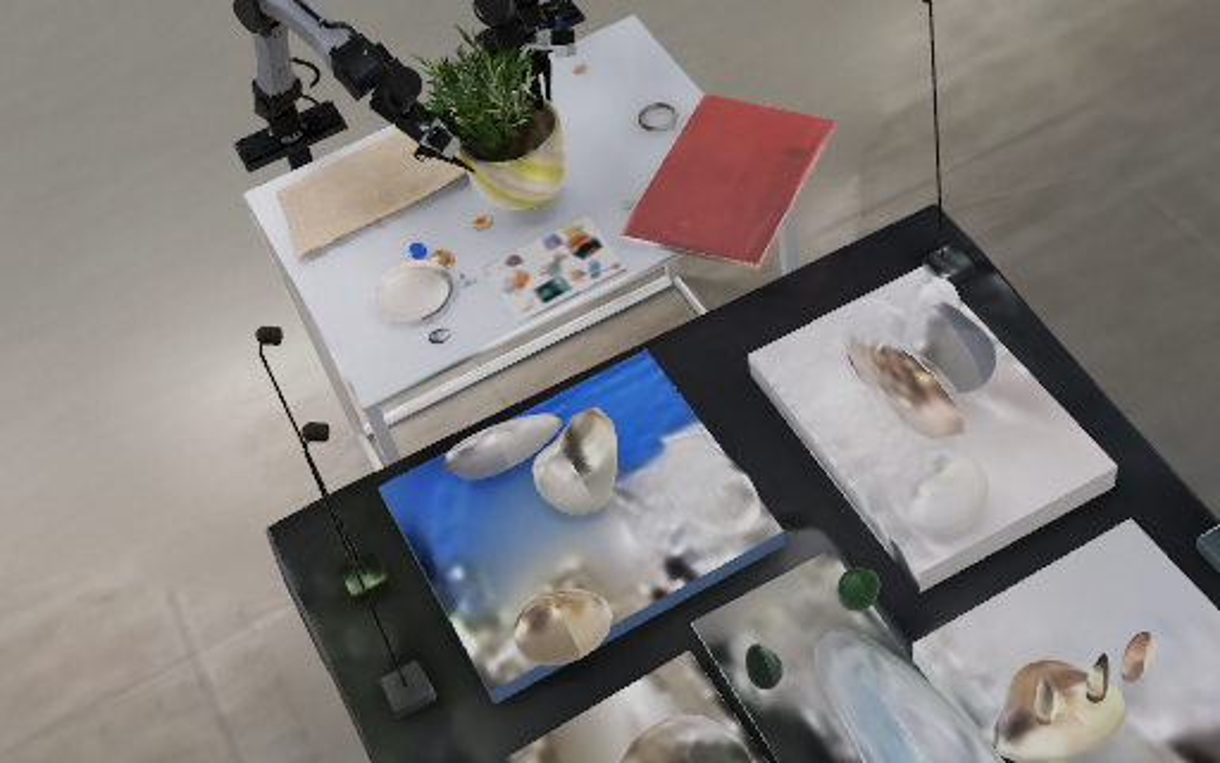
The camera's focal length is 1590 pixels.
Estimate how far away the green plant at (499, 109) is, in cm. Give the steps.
Physical span ≈ 31.3 cm
Edges: (459, 45), (554, 197)
Span in pixels = √((554 - 459)² + (197 - 45)²) = 179 px
Depth = focal length · physical span / span in pixels = 1590 · 31.3 / 179 = 278.0 cm
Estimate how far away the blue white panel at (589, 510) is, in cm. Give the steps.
Physical span ≈ 48.6 cm
Edges: (436, 596), (715, 441)
Span in pixels = √((715 - 436)² + (596 - 441)²) = 319 px
Depth = focal length · physical span / span in pixels = 1590 · 48.6 / 319 = 242.2 cm
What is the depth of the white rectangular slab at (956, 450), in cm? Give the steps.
Physical span ≈ 44.6 cm
Edges: (844, 305), (1023, 536)
Span in pixels = √((1023 - 844)² + (536 - 305)²) = 292 px
Depth = focal length · physical span / span in pixels = 1590 · 44.6 / 292 = 242.9 cm
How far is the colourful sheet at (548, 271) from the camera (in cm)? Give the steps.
Physical span ≈ 21.0 cm
Edges: (500, 296), (607, 242)
Span in pixels = √((607 - 500)² + (296 - 242)²) = 120 px
Depth = focal length · physical span / span in pixels = 1590 · 21.0 / 120 = 278.2 cm
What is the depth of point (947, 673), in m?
2.144
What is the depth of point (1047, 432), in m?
2.351
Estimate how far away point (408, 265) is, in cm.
279.5
